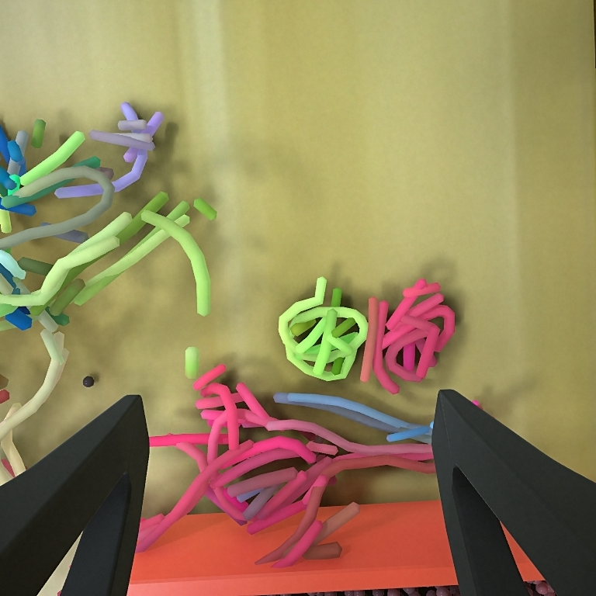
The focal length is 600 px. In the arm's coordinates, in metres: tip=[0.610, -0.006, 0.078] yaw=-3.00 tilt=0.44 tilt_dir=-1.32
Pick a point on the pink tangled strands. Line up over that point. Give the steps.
Pink tangled strands: pixel (414, 332)
Where the gripper would land: (305, 315)
Gap right in the picture ≈ 0.050 m
Gap up in the picture ≈ -0.008 m
Picture right, in the arm's axes = (cos(yaw), sin(yaw)) = (cos(-3.00), sin(-3.00)) = (-0.990, -0.141)
Picture up, in the arm's axes = (-sin(yaw), cos(yaw)) = (0.141, -0.990)
Move = gap right * picture right + gap up * picture up = 0.050 * (-0.990, -0.141) + (-0.008) * (0.141, -0.990) = (-0.051, 0.001) m
New position = tip + move = (0.610, -0.006) + (-0.051, 0.001) = (0.559, -0.005) m
Distance to move = sqrt((-0.051)^2 + 0.001^2) = 0.051 m
Already lined up (within 0.02 m)? 0.051 >= 0.02, so no
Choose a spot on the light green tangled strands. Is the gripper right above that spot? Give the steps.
Light green tangled strands: pixel (331, 313)
Where the gripper would land: (305, 315)
Gap right in the picture ≈ 0.012 m
Gap up in the picture ≈ 0.001 m
Picture right, in the arm's axes = (cos(yaw), sin(yaw)) = (cos(-3.00), sin(-3.00)) = (-0.990, -0.141)
Picture up, in the arm's axes = (-sin(yaw), cos(yaw)) = (0.141, -0.990)
Move = gap right * picture right + gap up * picture up = 0.012 * (-0.990, -0.141) + 0.001 * (0.141, -0.990) = (-0.012, -0.003) m
New position = tip + move = (0.610, -0.006) + (-0.012, -0.003) = (0.598, -0.009) m
Distance to move = sqrt((-0.012)^2 + (-0.003)^2) = 0.012 m
Lined up (within 0.02 m)? 0.012 < 0.02, so yes
